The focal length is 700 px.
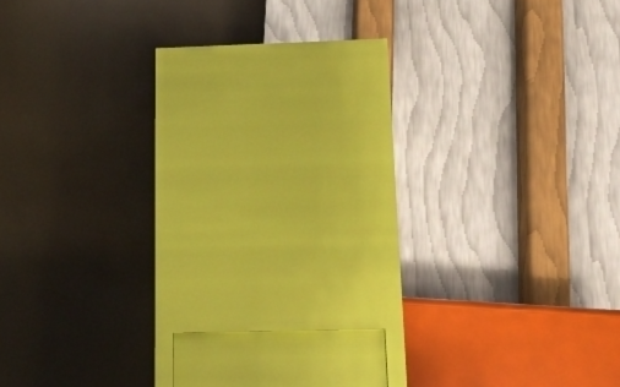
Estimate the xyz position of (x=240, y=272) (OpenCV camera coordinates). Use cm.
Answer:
(-0.9, 1.0, 8.5)

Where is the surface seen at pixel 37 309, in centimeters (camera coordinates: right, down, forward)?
(-9.2, 3.9, 22.6)

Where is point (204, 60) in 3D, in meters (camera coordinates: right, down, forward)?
(-0.014, -0.017, 0.091)

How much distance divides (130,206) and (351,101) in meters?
0.16

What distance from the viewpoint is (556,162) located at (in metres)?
0.18

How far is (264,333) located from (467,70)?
0.13 meters

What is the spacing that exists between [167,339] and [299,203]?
23mm

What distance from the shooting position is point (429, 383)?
0.13 meters

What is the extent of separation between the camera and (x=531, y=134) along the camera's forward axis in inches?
7.24

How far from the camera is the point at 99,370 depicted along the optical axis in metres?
0.22

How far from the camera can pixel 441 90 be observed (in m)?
0.19

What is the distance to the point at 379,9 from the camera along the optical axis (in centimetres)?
18.9

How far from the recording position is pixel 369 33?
187 millimetres

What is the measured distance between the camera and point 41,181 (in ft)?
0.78

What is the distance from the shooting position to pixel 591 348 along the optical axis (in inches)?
5.44
